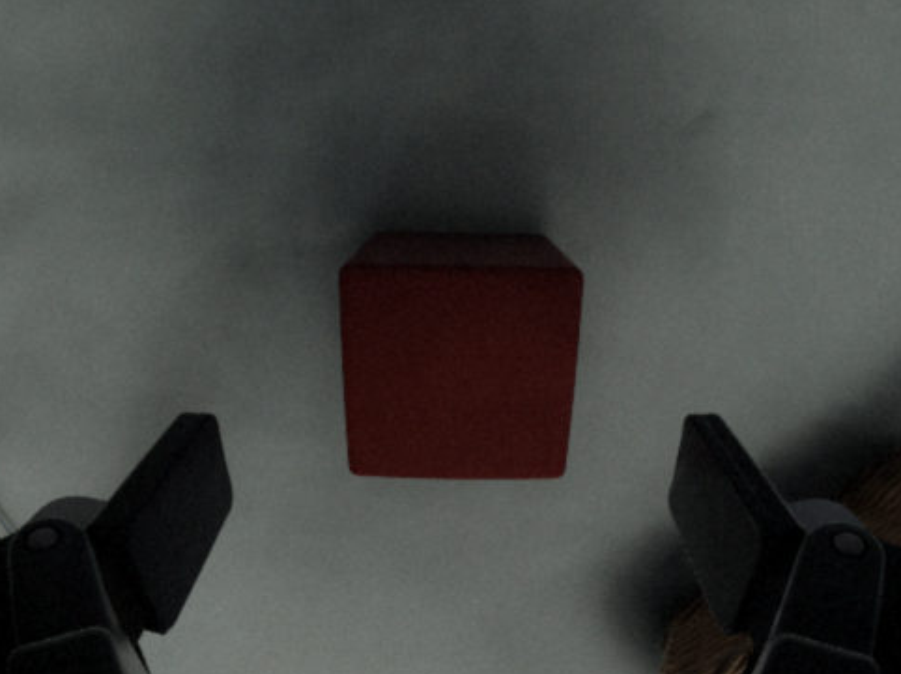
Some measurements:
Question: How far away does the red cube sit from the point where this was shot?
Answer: Approx. 11.1 cm

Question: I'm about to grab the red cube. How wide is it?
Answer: Approx. 4.9 cm

